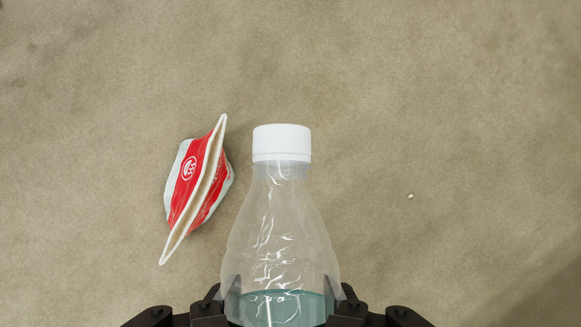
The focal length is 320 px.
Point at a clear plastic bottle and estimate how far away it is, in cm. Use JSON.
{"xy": [285, 284], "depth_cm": 13.3}
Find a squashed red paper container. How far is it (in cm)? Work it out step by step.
Location: (184, 202)
Opposite edges: (174, 251), (224, 113)
Size in the image = sqrt((224 - 174)^2 + (251 - 113)^2) = 147 px
Actual size: about 15.9 cm
Distance from the camera = focal length * actual size / size in the image = 320 * 15.9 / 147 = 34.6 cm
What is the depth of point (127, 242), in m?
0.422
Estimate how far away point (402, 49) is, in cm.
46.4
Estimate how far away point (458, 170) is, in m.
0.464
